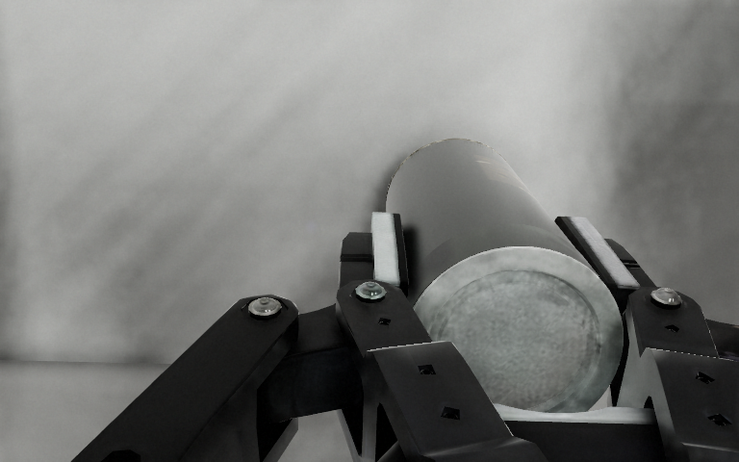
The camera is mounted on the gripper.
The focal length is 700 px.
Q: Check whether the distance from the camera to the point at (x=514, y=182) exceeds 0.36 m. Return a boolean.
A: False
